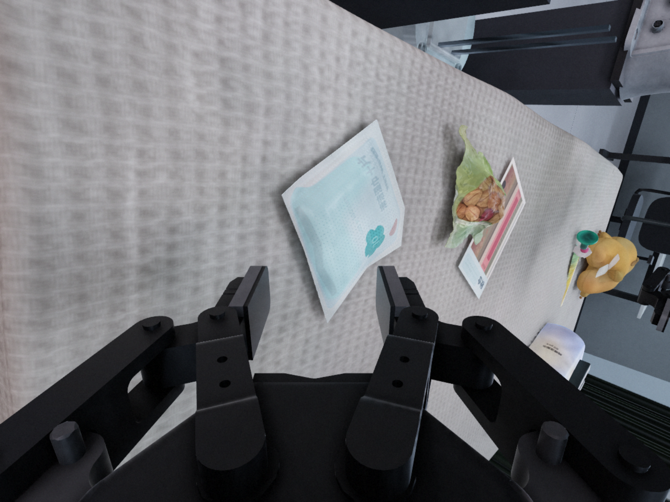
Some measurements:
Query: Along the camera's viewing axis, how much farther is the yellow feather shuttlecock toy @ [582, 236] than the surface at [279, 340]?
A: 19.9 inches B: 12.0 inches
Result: A
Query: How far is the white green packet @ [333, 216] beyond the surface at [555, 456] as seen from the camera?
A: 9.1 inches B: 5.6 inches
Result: B
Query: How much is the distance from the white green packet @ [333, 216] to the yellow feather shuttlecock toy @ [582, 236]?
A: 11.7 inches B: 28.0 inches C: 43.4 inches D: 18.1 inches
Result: B
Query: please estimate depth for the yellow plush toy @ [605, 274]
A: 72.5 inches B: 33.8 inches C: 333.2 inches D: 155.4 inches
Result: B
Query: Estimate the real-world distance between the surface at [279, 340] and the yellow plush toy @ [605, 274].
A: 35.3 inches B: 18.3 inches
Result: A
